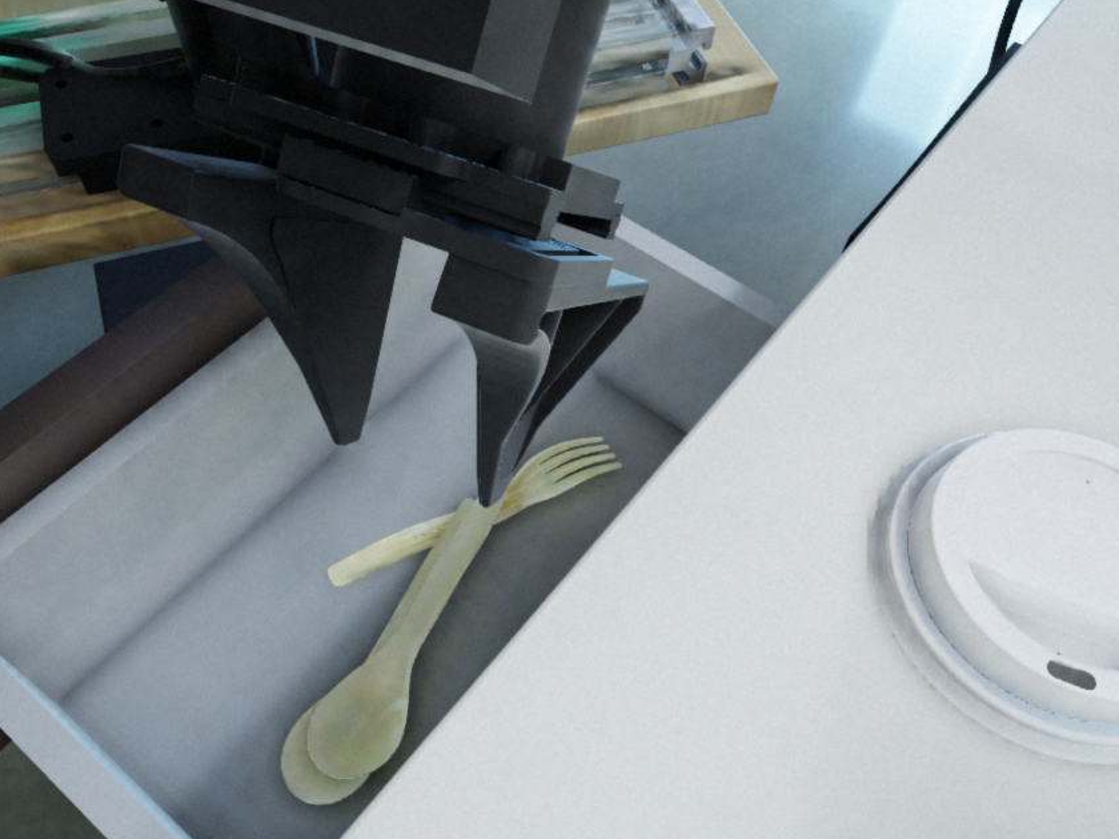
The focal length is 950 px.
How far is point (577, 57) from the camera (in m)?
0.208
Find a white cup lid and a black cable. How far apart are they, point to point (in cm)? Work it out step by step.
White cup lid: pixel (995, 561), depth ≈ 23.5 cm
Black cable: pixel (1005, 29), depth ≈ 64.9 cm
Gap in the image plane ≈ 37.6 cm
Depth gap = 64.9 - 23.5 = 41.4 cm
Straight-line distance = sqrt(gap in the image plane^2 + depth gap^2) = sqrt(37.6^2 + 41.4^2) = 55.9 cm
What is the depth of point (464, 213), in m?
0.183
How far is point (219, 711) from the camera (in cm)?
39.3
